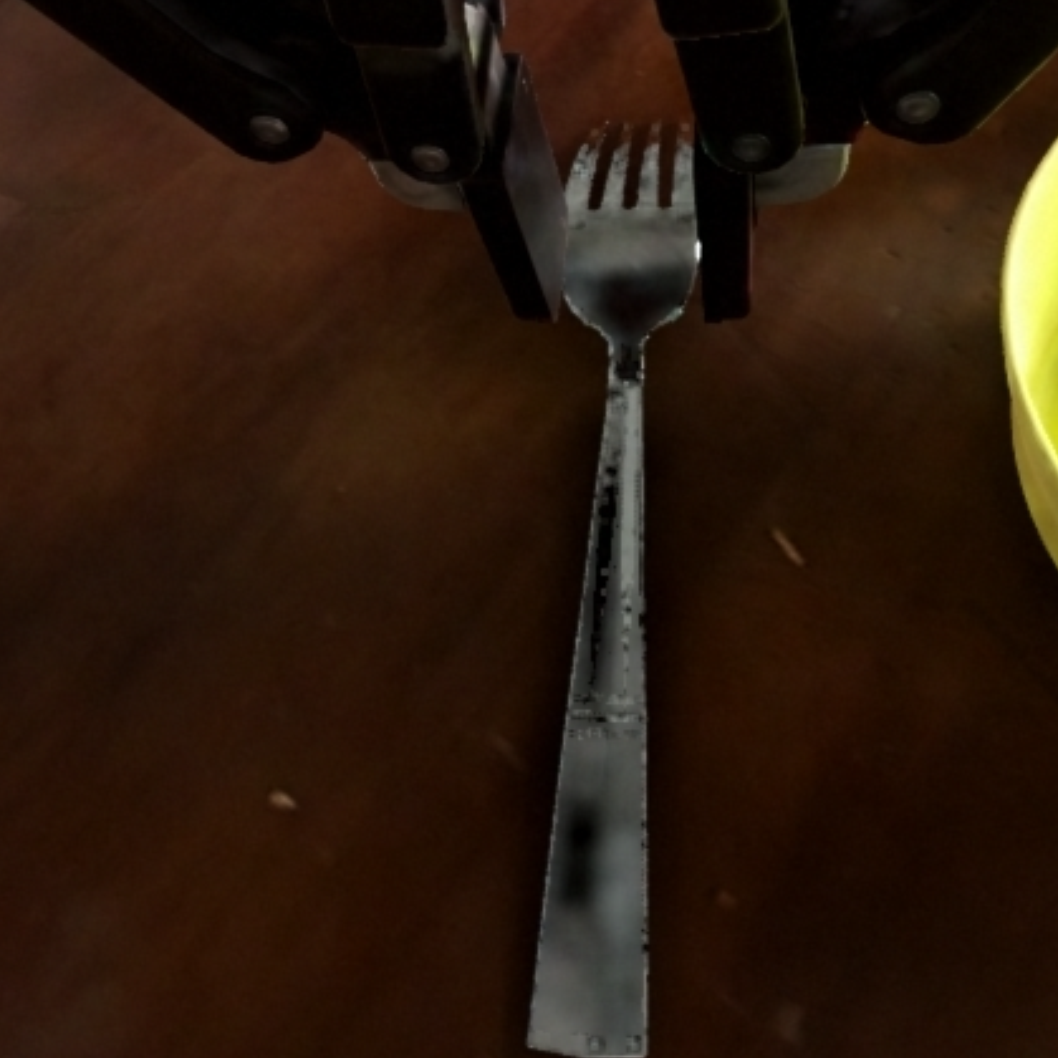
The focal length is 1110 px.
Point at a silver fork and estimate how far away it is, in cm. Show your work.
Pixel: (602, 862)
Edges: (595, 1057), (633, 209)
Span in the image = sqrt((633 - 595)^2 + (1057 - 209)^2) = 849 px
Physical span ≈ 14.5 cm
Depth = focal length * physical span / span in the image = 1110 * 14.5 / 849 = 19.0 cm
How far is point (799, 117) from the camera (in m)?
0.124
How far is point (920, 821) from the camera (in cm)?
17.6
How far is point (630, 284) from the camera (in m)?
0.212
